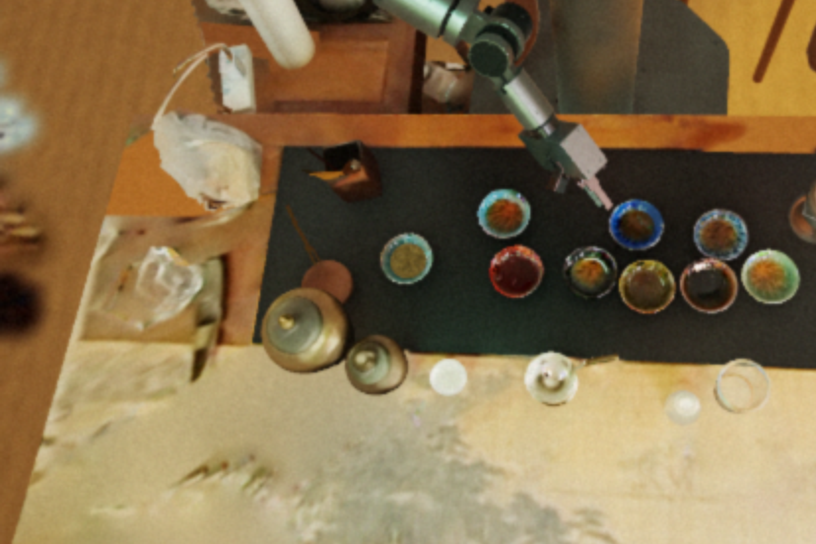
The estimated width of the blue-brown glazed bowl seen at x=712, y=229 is 0.08 meters.
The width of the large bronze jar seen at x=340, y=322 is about 0.13 meters.
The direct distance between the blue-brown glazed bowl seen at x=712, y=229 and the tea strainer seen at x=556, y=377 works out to 0.34 meters.
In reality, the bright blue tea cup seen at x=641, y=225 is 0.08 meters wide.
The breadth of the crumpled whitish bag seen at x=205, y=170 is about 0.19 meters.
